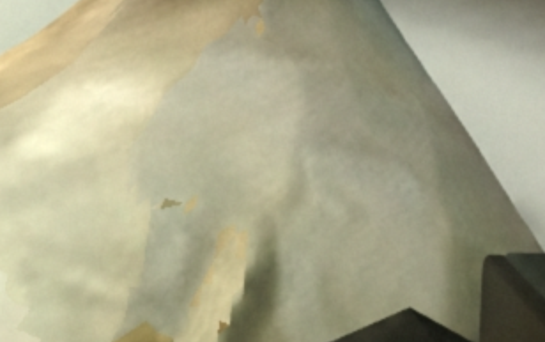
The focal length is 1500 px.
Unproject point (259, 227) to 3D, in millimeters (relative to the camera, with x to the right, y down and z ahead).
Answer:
(-1, 6, 154)

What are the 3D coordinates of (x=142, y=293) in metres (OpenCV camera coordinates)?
(-0.013, 0.012, 0.148)

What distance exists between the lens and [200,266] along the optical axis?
151 mm

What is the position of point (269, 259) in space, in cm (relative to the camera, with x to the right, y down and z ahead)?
(0.0, 0.9, 15.2)

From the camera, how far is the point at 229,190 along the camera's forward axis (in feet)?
0.518

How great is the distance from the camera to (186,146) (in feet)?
0.528

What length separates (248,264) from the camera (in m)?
0.149

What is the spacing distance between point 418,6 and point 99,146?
3.73 inches

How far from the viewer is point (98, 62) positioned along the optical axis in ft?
0.557

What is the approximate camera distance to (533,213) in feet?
0.729

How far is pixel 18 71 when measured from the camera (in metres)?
0.173

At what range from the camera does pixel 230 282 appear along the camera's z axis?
5.83 inches

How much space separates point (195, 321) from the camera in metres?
0.146

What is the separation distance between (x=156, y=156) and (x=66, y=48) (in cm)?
2.3
